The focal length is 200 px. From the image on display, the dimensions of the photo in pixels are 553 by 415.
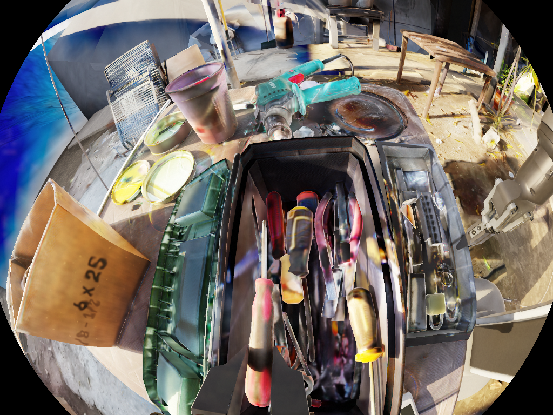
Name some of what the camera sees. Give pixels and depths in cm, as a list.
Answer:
- open brown box (99, 274): 18.6 cm
- shallow round tin (176, 139): 41.2 cm
- teal electric drill (284, 88): 35.5 cm
- pale yellow lid (157, 180): 37.3 cm
- yellow round lid (128, 188): 38.4 cm
- rectangular block (413, 307): 17.8 cm

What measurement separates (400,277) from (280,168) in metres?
0.175

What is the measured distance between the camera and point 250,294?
197mm

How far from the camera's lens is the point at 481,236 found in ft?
0.492

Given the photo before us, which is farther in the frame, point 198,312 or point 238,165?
point 238,165

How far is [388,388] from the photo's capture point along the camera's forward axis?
3.66 inches

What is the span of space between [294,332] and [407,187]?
25.8 cm

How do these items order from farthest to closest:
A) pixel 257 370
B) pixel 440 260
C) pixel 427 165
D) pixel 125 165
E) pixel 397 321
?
pixel 125 165 → pixel 427 165 → pixel 440 260 → pixel 397 321 → pixel 257 370

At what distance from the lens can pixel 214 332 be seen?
0.422 ft

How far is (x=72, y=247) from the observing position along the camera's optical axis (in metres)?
0.144

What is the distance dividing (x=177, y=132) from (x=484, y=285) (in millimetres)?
1224

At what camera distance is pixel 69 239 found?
0.141 metres

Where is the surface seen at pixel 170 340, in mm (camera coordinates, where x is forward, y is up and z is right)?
(180, -159, -126)

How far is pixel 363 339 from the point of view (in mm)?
129

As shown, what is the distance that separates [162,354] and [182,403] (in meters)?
0.071

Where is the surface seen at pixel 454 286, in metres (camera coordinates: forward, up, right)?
(0.181, -0.106, 0.241)

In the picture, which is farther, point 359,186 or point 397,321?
point 359,186

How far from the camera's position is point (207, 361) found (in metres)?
0.122
